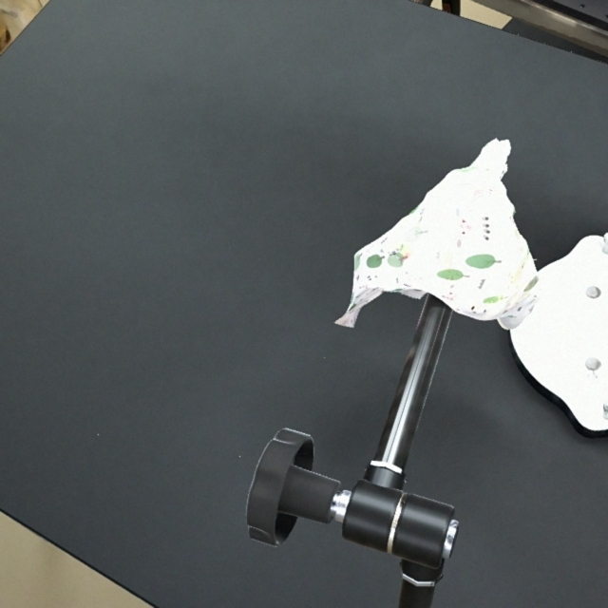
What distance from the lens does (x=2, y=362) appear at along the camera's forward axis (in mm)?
869

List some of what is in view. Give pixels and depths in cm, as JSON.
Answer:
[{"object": "white patterned cloth", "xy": [443, 250], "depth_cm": 59.4}]

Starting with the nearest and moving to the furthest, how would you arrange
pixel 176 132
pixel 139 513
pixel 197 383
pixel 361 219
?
pixel 139 513 < pixel 197 383 < pixel 361 219 < pixel 176 132

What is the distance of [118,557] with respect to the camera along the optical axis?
2.520 feet

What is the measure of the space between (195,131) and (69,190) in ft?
0.479

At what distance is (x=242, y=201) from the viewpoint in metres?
0.926

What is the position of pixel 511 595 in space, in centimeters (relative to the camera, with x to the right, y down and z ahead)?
(16.3, 22.9, 71.8)

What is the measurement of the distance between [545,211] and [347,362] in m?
0.246

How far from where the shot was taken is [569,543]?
0.732 metres

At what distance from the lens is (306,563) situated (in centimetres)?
74.8

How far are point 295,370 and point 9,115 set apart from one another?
46.0 centimetres

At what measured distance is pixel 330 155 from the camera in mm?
941

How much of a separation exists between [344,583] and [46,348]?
0.360 metres

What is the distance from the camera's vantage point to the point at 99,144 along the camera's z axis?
0.982m

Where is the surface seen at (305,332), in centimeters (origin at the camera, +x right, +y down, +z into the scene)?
(0.1, 2.6, 84.8)

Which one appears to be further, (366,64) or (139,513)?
(366,64)

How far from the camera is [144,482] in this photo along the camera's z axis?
79.7 centimetres

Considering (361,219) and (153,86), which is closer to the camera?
(361,219)
